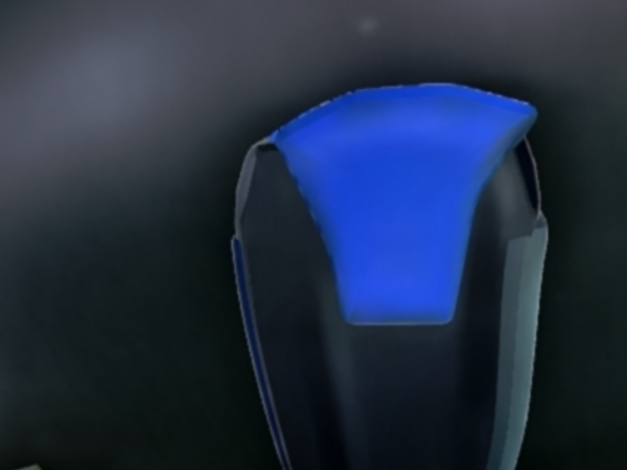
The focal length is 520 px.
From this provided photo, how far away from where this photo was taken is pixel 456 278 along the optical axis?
0.053 metres

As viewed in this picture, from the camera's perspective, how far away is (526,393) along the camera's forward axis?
57 mm

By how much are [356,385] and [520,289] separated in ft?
0.075

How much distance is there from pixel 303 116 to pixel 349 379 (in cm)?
3.1

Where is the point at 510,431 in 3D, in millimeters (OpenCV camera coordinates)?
(24, 25, 59)

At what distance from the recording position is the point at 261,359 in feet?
0.207

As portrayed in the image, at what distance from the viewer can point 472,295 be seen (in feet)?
0.178

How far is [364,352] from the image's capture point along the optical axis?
5.9 cm

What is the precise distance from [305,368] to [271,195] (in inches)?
0.85

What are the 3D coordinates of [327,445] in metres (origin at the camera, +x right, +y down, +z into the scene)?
(0.001, 0.028, 0.066)

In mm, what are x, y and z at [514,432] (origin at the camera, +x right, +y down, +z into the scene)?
(25, 26, 59)

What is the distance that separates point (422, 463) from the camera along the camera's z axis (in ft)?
0.210

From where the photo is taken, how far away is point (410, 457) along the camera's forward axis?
0.210ft

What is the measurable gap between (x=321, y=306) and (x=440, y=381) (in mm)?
17

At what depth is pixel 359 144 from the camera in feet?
0.166

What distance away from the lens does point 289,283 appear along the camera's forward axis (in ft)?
0.190

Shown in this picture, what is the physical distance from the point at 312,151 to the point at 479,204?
0.70 inches

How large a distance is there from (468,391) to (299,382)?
0.068ft
